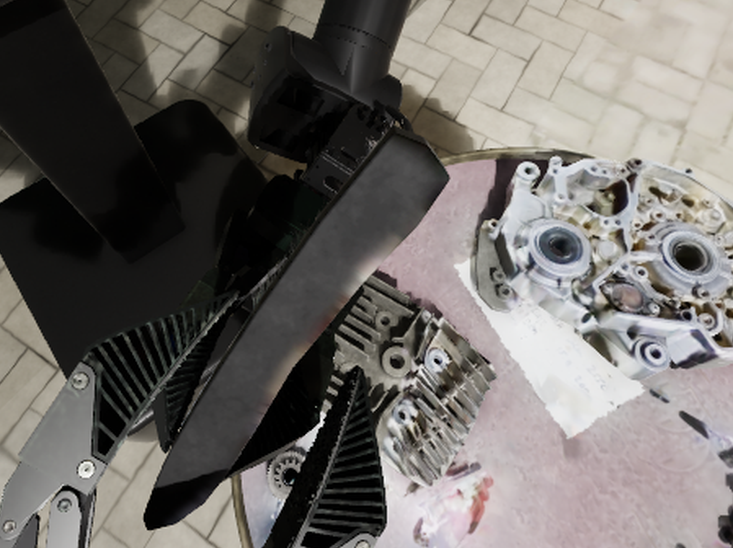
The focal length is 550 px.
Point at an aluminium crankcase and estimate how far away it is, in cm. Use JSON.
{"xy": [634, 247], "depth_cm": 51.6}
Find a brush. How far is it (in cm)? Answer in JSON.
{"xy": [211, 436], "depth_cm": 22.4}
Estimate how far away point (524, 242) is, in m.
0.516
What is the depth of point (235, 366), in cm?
21.2
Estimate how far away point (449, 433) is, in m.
0.460
